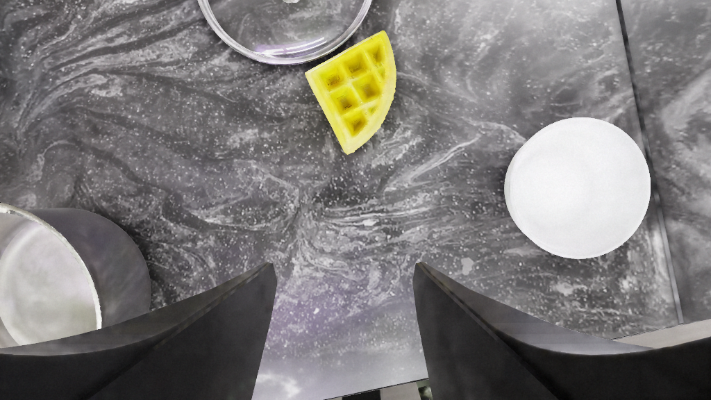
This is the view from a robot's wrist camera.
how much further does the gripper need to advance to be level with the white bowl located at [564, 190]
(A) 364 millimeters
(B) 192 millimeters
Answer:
(B) 192 millimeters
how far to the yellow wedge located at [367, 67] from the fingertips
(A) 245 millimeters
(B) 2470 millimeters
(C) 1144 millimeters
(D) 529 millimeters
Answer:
(A) 245 millimeters
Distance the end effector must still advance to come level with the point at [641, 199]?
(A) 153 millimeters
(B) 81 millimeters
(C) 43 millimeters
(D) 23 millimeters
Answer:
(A) 153 millimeters
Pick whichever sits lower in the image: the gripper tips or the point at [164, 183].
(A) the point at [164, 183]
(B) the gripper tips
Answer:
(B) the gripper tips
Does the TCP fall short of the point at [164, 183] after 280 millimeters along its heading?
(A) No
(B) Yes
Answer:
(A) No
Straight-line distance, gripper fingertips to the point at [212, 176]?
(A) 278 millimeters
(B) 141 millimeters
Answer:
(A) 278 millimeters
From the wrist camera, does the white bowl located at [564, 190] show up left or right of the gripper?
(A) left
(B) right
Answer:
(B) right
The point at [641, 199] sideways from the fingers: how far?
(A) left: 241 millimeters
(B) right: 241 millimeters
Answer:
(B) right: 241 millimeters
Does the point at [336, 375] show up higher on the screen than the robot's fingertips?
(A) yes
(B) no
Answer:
(B) no
